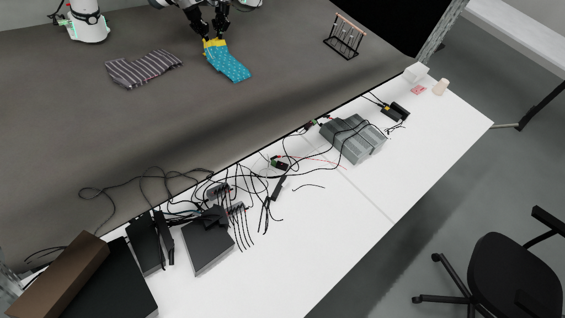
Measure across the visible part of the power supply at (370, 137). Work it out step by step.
Physical size ≈ 12.9 cm
Edge pixels: (363, 127), (379, 148)
Apparent size = √((379 - 363)² + (148 - 127)²) = 26 px
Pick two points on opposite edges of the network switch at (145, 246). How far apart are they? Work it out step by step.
Physical size ≈ 18.6 cm
Edge pixels: (136, 219), (154, 272)
Apparent size = √((154 - 136)² + (272 - 219)²) = 56 px
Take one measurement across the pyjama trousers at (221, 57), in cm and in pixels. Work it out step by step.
Physical size ≈ 26.2 cm
Edge pixels: (208, 40), (240, 81)
Apparent size = √((240 - 208)² + (81 - 40)²) = 52 px
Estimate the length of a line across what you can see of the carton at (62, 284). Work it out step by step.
Physical size ≈ 10.8 cm
Edge pixels: (45, 268), (74, 296)
Apparent size = √((74 - 45)² + (296 - 268)²) = 40 px
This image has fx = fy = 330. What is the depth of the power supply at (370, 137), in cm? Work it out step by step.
Depth = focal length · physical size / apparent size = 330 · 12.9 / 26 = 163.7 cm
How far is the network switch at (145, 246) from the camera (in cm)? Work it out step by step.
Depth = focal length · physical size / apparent size = 330 · 18.6 / 56 = 109.6 cm
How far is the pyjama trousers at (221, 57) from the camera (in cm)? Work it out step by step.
Depth = focal length · physical size / apparent size = 330 · 26.2 / 52 = 166.3 cm
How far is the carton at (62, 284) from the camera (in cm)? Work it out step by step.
Depth = focal length · physical size / apparent size = 330 · 10.8 / 40 = 89.1 cm
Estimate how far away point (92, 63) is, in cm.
156.6
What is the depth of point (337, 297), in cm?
192.2
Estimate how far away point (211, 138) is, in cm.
145.5
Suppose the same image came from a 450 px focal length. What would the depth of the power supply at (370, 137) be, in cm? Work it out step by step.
Depth = focal length · physical size / apparent size = 450 · 12.9 / 26 = 223.3 cm
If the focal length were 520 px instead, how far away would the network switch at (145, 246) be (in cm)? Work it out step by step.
Depth = focal length · physical size / apparent size = 520 · 18.6 / 56 = 172.7 cm
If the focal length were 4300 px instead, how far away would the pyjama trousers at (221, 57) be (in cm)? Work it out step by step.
Depth = focal length · physical size / apparent size = 4300 · 26.2 / 52 = 2166.5 cm
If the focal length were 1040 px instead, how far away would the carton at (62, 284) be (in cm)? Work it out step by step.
Depth = focal length · physical size / apparent size = 1040 · 10.8 / 40 = 280.8 cm
